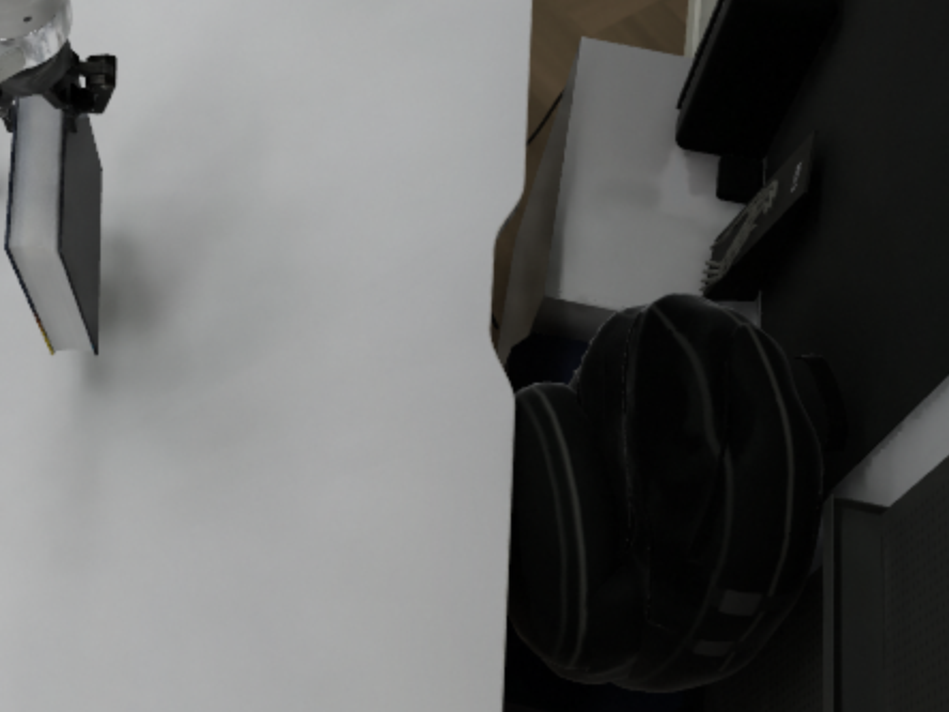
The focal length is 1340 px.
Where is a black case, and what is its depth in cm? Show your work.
Location: (770, 16)
Opposite edges: (705, 33), (807, 74)
Apparent size = √((807 - 705)² + (74 - 33)²) = 110 px
Physical size ≈ 13.0 cm
Depth = focal length · physical size / apparent size = 1340 · 13.0 / 110 = 158.4 cm
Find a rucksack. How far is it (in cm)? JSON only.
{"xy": [708, 480], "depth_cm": 114.9}
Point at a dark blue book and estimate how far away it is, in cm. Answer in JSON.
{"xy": [50, 234], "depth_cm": 109.2}
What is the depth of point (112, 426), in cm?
132.8
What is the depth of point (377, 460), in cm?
132.2
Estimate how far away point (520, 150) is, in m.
1.532
